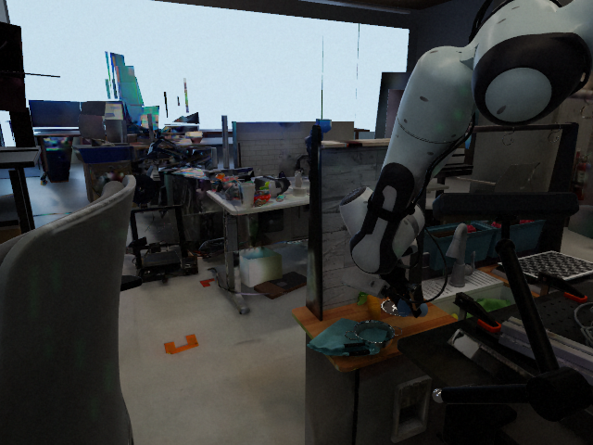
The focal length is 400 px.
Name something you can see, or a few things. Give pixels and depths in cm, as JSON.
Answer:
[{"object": "steel pot", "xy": [383, 346], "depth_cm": 90.7}, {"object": "blue cloth", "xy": [326, 346], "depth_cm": 91.8}, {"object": "desk", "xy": [6, 212], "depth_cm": 135.9}]

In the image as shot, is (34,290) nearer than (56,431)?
Yes

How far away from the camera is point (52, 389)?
0.44 m

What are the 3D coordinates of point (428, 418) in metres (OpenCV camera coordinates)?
(0.362, 0.535, 1.060)

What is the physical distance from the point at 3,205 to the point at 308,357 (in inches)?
46.82

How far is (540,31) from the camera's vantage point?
16.59 inches

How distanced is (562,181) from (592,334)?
928mm

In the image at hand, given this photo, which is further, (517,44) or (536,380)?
(517,44)

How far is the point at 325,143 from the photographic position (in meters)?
0.98

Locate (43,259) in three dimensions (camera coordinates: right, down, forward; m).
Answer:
(-0.230, 0.033, 0.375)

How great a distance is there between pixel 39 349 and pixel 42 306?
0.05 metres

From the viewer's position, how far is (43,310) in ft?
1.30

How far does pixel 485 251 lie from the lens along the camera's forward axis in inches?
52.45

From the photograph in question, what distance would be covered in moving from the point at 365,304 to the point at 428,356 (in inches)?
19.15

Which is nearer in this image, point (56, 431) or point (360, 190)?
point (56, 431)

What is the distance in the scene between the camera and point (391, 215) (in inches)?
25.64

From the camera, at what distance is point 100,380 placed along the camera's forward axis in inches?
22.48

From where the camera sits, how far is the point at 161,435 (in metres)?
1.44
